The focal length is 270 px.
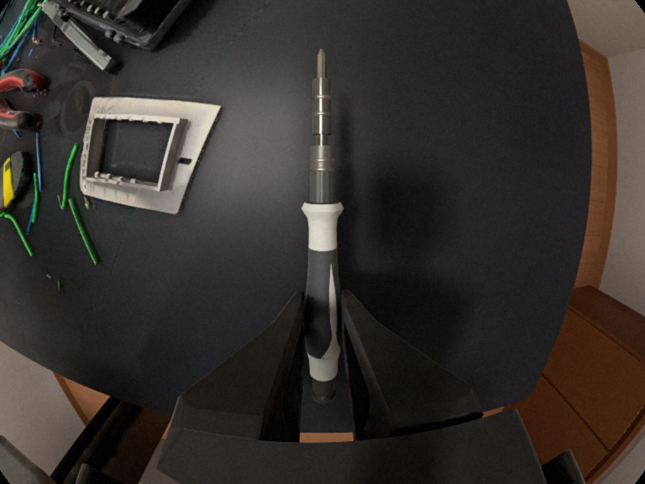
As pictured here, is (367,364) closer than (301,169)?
Yes

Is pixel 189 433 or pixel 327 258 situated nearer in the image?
pixel 189 433

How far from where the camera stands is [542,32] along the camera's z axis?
11.1cm

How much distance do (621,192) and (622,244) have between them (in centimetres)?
27.8

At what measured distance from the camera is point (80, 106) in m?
0.126

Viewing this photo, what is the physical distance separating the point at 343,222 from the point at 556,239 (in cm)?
16.4

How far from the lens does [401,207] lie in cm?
14.7

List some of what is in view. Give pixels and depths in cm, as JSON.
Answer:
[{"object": "green wire offcut", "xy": [97, 263], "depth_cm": 15.2}, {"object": "long grey bar", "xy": [88, 44], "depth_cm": 10.3}]

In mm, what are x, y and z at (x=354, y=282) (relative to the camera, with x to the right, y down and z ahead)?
(19, 24, 158)

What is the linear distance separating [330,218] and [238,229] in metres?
0.072

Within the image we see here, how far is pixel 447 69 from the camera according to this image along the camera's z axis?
126 mm

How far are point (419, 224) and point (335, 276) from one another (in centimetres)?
6.9

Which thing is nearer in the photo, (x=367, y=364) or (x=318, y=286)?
(x=367, y=364)

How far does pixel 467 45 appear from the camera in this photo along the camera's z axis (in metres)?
0.120

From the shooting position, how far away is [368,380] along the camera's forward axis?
6.0cm

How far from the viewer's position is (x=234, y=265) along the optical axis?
15.5 centimetres

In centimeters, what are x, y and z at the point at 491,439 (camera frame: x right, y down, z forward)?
(3.0, 3.5, 3.3)

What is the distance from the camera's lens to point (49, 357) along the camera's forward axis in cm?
18.7
